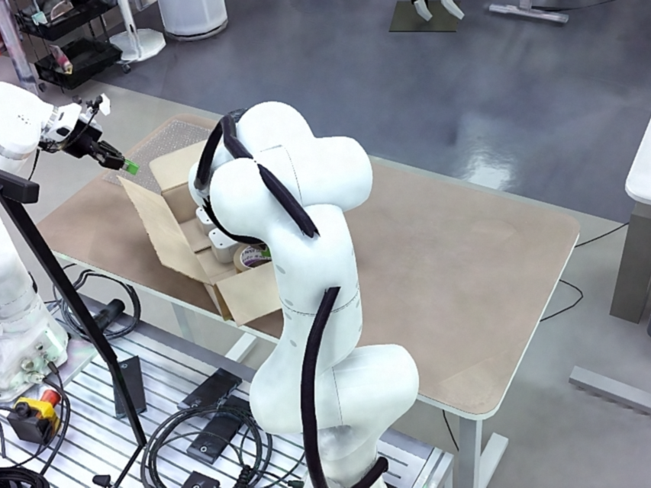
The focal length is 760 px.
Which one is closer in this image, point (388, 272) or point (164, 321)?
point (388, 272)

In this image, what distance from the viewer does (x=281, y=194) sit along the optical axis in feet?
3.199

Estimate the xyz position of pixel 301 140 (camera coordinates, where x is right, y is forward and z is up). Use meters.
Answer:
(-0.034, 1.055, 0.143)

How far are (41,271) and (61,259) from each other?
92 millimetres

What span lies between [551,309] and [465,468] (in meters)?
0.874

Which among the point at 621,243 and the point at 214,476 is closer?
the point at 214,476

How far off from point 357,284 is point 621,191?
239.6 centimetres

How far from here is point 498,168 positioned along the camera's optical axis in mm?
3300

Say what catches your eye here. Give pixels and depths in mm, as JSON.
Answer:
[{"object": "black cylinder", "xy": [102, 316], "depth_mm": 1785}]

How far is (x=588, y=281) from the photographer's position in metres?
2.760

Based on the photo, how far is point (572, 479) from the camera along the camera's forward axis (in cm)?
220.1

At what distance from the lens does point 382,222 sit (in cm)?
176.9

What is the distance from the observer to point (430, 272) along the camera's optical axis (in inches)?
64.25

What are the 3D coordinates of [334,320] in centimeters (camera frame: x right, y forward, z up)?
(1.2, 101.9, -10.2)

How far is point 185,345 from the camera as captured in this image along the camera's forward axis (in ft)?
5.725

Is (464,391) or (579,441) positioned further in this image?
(579,441)

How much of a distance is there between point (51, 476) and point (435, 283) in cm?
86.2

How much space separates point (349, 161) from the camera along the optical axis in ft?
3.324
